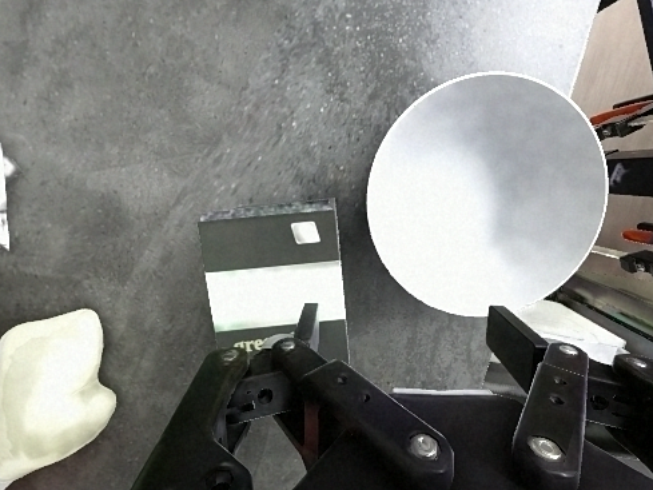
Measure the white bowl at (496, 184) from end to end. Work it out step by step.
Actual size ≈ 17.4 cm
Opposite edges: (398, 282), (575, 105)
Size in the image = √((575 − 398)² + (282 − 105)²) = 250 px
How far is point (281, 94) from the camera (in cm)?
25.7
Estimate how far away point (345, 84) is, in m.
0.26
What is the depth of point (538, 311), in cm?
94.5
